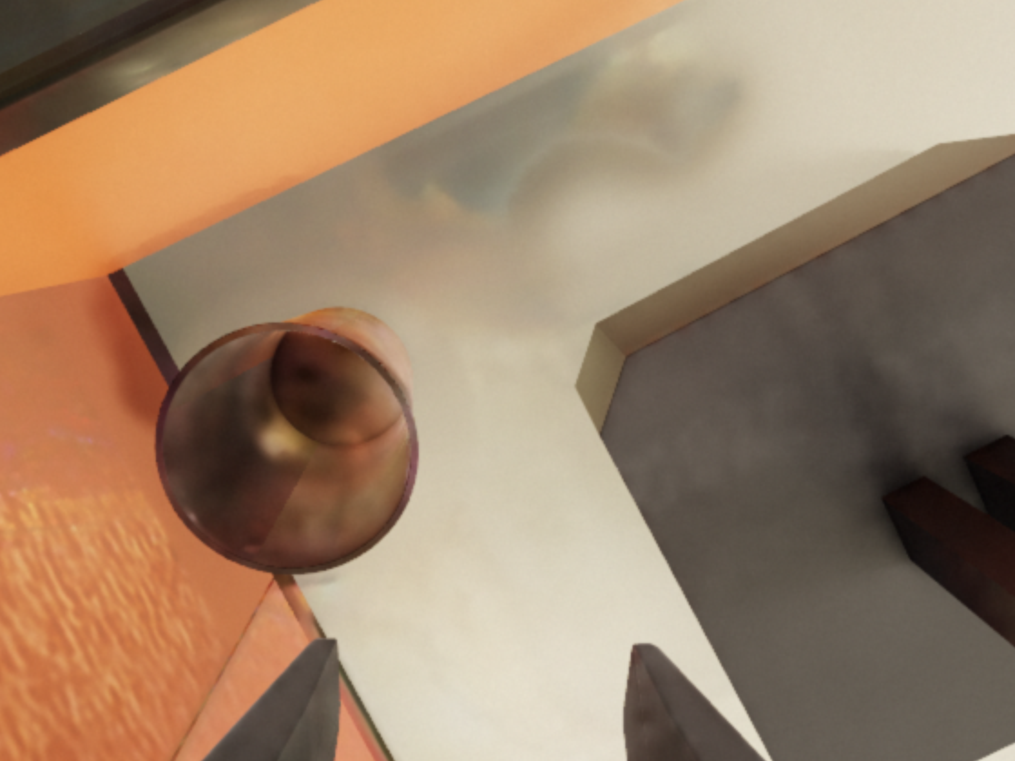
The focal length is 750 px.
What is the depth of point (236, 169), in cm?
61.0
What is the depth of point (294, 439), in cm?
98.1
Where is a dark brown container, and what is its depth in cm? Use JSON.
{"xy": [341, 459], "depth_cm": 97.0}
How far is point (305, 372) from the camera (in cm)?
99.3
